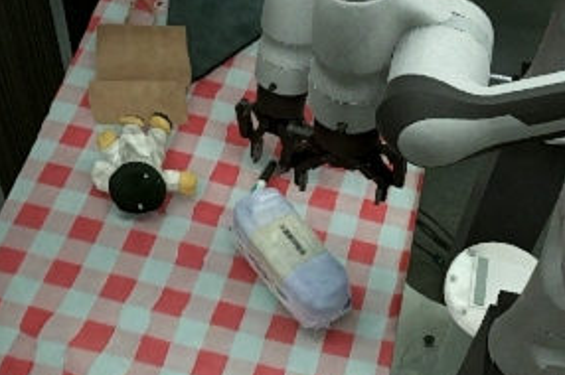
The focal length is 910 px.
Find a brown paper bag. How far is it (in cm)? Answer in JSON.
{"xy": [125, 85], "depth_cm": 151.1}
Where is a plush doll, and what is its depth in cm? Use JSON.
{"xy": [143, 170], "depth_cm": 134.9}
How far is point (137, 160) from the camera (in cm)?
137.7
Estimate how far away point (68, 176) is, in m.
1.415
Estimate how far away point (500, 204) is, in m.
1.794
